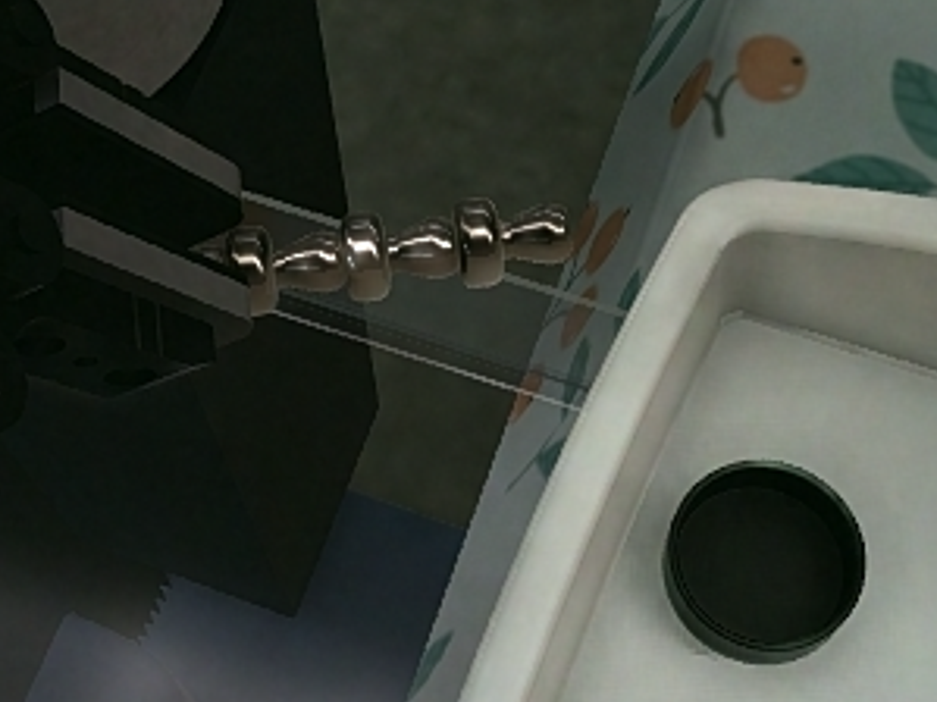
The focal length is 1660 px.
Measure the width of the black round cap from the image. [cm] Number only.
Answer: 2.9
